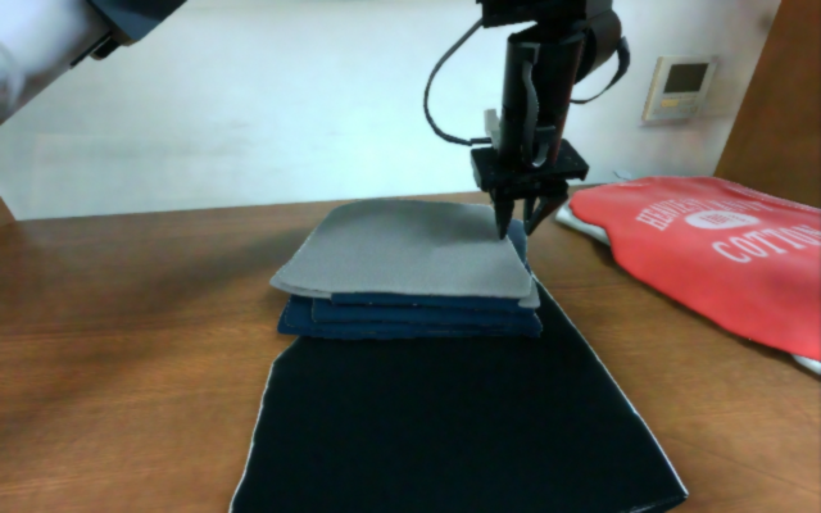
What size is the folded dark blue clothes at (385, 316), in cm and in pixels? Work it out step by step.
True span ≈ 26.0 cm
Opposite edges: (281, 316), (537, 316)
Span in pixels = 537 - 281 = 256 px
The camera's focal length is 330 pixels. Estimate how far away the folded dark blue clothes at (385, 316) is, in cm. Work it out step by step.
Distance from the camera = focal length · true span / span in pixels = 330 · 26.0 / 256 = 33.5 cm
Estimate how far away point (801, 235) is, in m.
0.463
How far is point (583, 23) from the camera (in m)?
0.259
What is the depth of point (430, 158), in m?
0.729
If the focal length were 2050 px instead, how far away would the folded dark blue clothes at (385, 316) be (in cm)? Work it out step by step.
Distance from the camera = focal length · true span / span in pixels = 2050 · 26.0 / 256 = 208.2 cm
